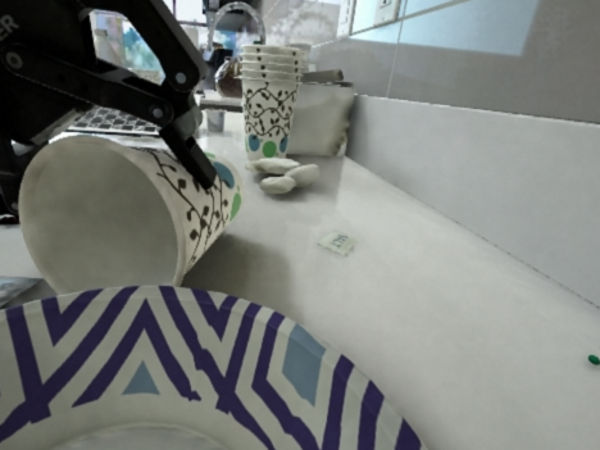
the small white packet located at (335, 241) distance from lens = 0.251 metres.
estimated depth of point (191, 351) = 0.109 metres.
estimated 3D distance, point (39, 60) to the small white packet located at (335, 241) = 0.202 metres.
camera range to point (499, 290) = 0.220 metres.
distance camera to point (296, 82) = 0.430 metres.
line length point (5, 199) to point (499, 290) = 0.292 metres.
